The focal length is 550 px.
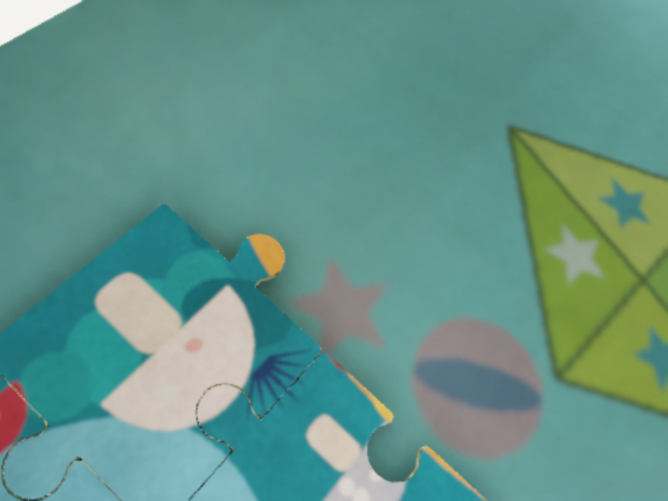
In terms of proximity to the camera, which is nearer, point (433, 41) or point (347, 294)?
point (347, 294)

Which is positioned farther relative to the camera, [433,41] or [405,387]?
[433,41]

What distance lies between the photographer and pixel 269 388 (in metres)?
0.106

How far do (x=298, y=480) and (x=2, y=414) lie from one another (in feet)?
0.175

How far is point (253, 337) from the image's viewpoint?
0.359 ft

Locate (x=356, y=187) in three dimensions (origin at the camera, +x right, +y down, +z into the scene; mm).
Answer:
(5, -15, 132)

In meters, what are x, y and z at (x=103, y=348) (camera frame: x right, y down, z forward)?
(-0.043, 0.018, 0.102)

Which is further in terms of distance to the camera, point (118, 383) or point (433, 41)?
point (433, 41)

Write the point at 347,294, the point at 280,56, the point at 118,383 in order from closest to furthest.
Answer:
1. the point at 118,383
2. the point at 347,294
3. the point at 280,56

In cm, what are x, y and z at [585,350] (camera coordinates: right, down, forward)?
(5.7, 2.3, 12.9)

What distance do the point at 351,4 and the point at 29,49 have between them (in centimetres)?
8.4

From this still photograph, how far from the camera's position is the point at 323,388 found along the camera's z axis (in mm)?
109

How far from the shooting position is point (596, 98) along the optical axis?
0.163 metres

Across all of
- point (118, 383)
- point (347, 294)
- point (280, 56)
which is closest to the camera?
point (118, 383)

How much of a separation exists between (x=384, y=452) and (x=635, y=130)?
11.8cm

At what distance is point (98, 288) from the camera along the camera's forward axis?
106mm

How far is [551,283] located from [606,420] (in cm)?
3.2

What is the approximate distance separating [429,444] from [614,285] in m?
0.063

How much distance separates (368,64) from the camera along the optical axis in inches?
5.84

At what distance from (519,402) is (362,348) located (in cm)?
3.6

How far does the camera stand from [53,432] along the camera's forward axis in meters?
0.095

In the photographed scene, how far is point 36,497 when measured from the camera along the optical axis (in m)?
0.090

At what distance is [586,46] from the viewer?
6.72 inches
